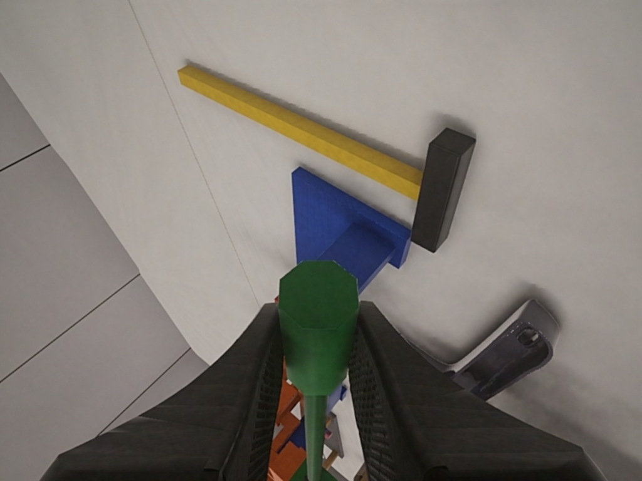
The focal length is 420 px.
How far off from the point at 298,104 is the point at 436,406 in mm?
246

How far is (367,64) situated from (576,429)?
0.293m

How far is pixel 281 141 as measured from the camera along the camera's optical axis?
317 mm

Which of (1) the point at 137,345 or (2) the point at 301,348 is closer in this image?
(2) the point at 301,348

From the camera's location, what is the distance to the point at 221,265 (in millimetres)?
605

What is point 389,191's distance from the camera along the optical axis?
0.900ft

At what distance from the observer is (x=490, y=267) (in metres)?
0.258

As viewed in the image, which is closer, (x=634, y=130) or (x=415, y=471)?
(x=415, y=471)

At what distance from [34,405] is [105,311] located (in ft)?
0.922

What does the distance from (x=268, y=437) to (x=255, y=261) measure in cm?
42.0

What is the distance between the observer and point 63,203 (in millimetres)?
925

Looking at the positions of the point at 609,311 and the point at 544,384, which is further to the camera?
the point at 544,384

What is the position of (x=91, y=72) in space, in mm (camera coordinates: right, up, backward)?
(-258, 189, -471)

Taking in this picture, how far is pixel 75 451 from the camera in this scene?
0.052 metres

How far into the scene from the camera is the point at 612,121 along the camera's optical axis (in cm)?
16.5

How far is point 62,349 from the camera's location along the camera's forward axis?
1.059 m

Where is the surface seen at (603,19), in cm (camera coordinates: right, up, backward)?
(9.9, 7.8, -14.7)
